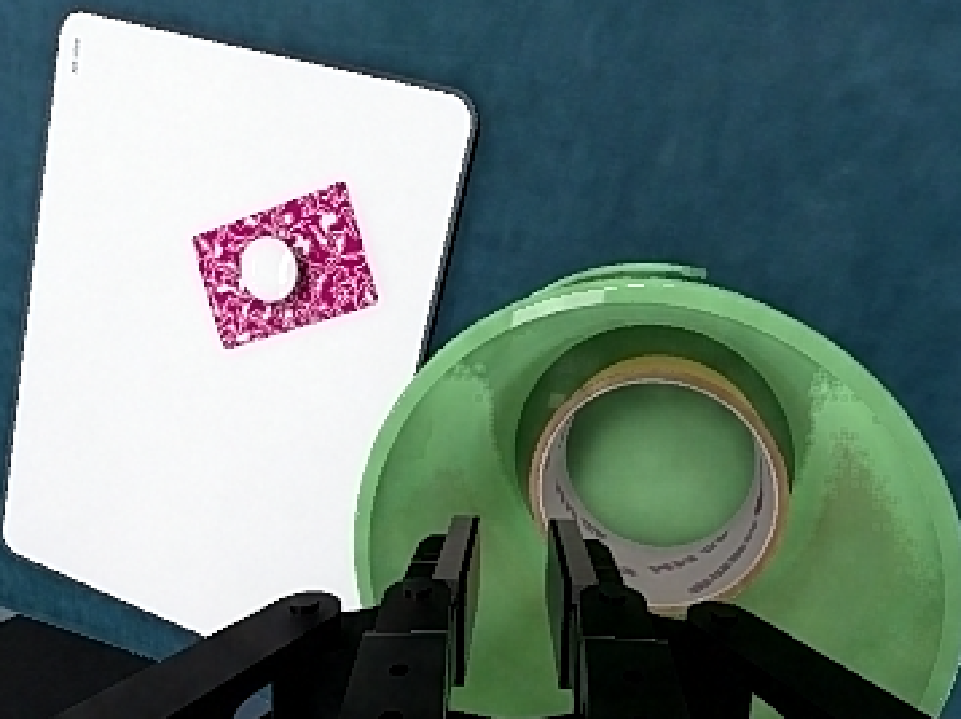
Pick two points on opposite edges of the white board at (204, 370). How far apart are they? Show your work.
Physical span ≈ 29.4 cm
Edge pixels: (150, 617), (275, 48)
Span in pixels = √((275 - 150)² + (617 - 48)²) = 583 px
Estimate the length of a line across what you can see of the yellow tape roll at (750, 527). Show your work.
Physical span ≈ 8.5 cm
Edge pixels: (555, 411), (776, 549)
Span in pixels = √((776 - 555)² + (549 - 411)²) = 261 px
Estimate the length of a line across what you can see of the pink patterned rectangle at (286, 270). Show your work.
Physical span ≈ 5.6 cm
Edge pixels: (267, 209), (303, 326)
Span in pixels = √((303 - 267)² + (326 - 209)²) = 122 px
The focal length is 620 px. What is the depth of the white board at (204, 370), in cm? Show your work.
Depth = focal length · physical span / span in pixels = 620 · 29.4 / 583 = 31.3 cm
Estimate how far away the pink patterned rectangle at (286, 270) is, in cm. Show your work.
Depth = focal length · physical span / span in pixels = 620 · 5.6 / 122 = 28.5 cm
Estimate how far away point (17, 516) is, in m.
0.35
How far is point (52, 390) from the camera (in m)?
0.33
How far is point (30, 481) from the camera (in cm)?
34.0
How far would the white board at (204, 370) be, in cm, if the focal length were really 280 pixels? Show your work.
Depth = focal length · physical span / span in pixels = 280 · 29.4 / 583 = 14.1 cm
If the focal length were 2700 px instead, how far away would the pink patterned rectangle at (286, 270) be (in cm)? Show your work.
Depth = focal length · physical span / span in pixels = 2700 · 5.6 / 122 = 123.9 cm
